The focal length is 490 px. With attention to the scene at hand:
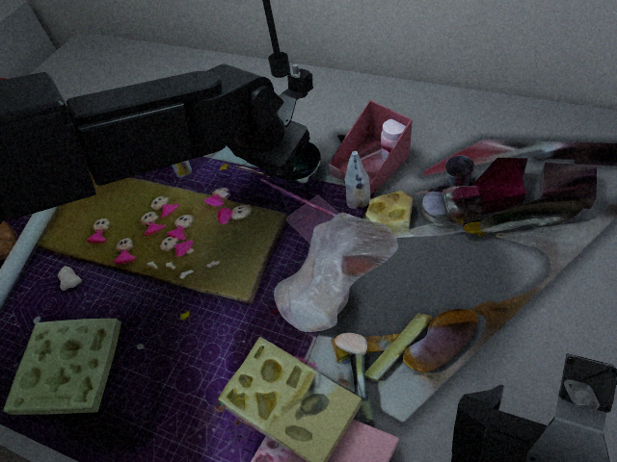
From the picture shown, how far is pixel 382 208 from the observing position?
26.04 inches

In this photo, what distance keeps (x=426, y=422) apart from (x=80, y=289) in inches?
18.68

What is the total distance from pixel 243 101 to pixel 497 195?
0.345m

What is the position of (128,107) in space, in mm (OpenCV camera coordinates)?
(-169, -117, 458)

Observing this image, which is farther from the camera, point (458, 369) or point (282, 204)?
point (282, 204)

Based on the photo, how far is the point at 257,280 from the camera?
0.620 m

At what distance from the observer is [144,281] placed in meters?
0.653

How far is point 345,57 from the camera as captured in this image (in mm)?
889

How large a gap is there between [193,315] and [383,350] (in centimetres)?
24.0

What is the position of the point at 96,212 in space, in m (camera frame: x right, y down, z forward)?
(-0.316, -0.028, 0.726)

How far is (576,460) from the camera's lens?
0.956ft

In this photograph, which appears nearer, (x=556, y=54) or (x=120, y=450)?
(x=120, y=450)

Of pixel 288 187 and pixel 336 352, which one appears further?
pixel 288 187

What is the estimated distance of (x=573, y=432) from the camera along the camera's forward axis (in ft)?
0.945

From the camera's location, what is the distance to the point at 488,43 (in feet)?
2.500

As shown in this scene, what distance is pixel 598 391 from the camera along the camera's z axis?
267 millimetres

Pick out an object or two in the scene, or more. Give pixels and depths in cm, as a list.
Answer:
- olive board (239, 252): 64.8 cm
- yellow silicone block mold (295, 401): 49.5 cm
- small cup (456, 178): 65.2 cm
- pale green silicone mold (70, 381): 56.3 cm

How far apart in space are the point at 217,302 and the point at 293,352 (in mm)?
123
